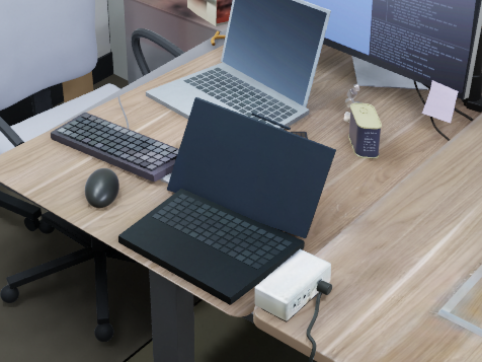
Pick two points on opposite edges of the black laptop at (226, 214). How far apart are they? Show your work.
Real size ≈ 36.4 cm
Endpoints: (189, 281), (275, 126)
Size in pixels = √((275 - 189)² + (281 - 126)²) = 177 px
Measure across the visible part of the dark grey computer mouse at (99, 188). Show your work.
Real size ≈ 7.2 cm
Endpoints: (85, 188), (119, 188)
Size in pixels = 119 - 85 = 34 px
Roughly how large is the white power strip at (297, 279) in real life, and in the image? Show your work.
Real size ≈ 14.5 cm
Endpoints: (264, 310), (320, 259)
Size in pixels = √((320 - 264)² + (310 - 259)²) = 76 px
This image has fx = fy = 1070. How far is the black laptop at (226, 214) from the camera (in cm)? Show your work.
Depth = focal length · real size / size in pixels = 1070 · 36.4 / 177 = 220.0 cm
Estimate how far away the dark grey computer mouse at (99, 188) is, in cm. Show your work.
Depth = focal length · real size / size in pixels = 1070 · 7.2 / 34 = 226.6 cm
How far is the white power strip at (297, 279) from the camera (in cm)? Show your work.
Depth = focal length · real size / size in pixels = 1070 · 14.5 / 76 = 204.1 cm
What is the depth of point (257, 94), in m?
2.612
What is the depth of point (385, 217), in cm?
215.6
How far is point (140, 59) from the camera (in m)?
3.278
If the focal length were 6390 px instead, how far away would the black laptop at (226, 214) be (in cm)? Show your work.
Depth = focal length · real size / size in pixels = 6390 · 36.4 / 177 = 1314.1 cm
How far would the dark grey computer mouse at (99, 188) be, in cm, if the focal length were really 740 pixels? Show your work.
Depth = focal length · real size / size in pixels = 740 · 7.2 / 34 = 156.7 cm
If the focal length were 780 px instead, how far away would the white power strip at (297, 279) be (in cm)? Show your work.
Depth = focal length · real size / size in pixels = 780 · 14.5 / 76 = 148.8 cm
